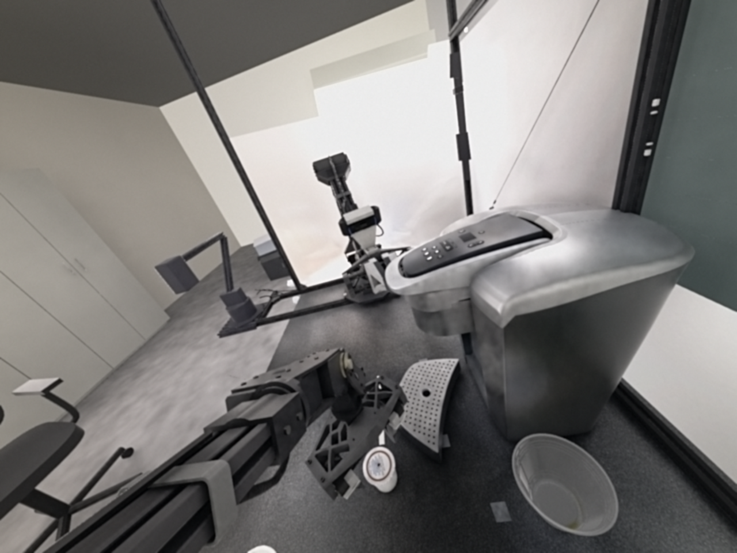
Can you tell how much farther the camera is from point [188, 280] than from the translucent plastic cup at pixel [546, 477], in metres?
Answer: roughly 0.396 m
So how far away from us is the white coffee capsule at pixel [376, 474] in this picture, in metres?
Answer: roughly 0.371 m
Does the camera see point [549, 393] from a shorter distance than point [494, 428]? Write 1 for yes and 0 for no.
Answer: 1
